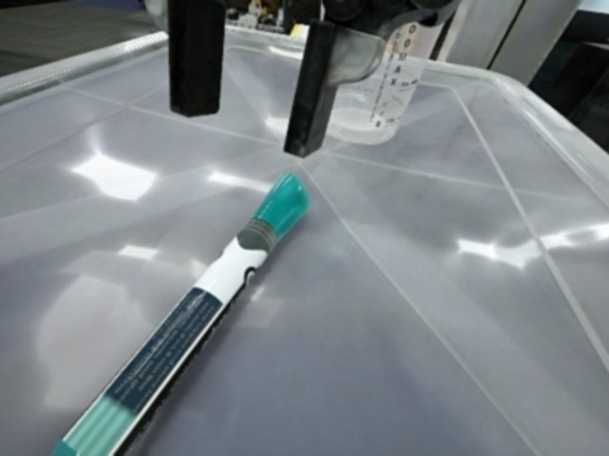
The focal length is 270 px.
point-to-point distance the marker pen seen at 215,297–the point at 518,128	30.1 centimeters.
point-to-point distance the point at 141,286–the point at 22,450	5.2 centimeters.
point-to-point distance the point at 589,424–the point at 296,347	9.4 centimeters.
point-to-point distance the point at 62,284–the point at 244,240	7.0 centimeters.
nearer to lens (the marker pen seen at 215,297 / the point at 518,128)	The marker pen seen at 215,297.
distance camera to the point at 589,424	8.7 centimeters.
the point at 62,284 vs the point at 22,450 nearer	The point at 22,450.
